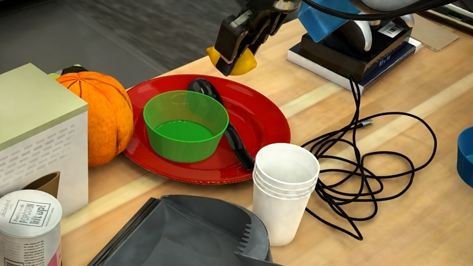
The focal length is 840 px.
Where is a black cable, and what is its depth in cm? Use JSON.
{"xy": [363, 121], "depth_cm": 129.3}
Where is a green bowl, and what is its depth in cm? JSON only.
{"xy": [176, 137], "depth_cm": 120.1}
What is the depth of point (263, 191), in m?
1.005
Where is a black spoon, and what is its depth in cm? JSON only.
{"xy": [247, 158], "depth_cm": 115.2}
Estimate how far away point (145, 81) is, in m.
1.271
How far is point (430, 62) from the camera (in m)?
1.475
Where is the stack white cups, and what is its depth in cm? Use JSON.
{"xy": [294, 180], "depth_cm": 106.6}
